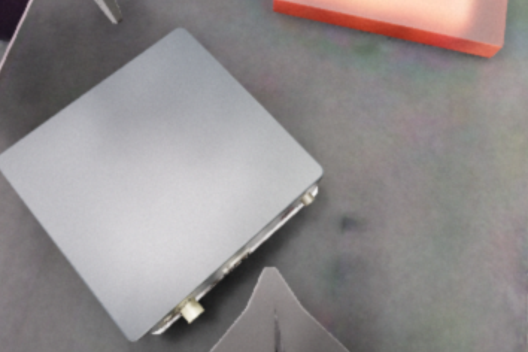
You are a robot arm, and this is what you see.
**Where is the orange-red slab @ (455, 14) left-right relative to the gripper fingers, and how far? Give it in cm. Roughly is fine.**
11 right

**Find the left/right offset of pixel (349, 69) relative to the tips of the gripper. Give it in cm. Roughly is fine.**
5 right

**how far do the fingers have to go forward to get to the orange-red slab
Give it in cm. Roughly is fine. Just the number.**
12

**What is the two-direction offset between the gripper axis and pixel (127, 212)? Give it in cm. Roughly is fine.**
6 left and 2 up

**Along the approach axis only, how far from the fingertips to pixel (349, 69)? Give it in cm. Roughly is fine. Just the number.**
11

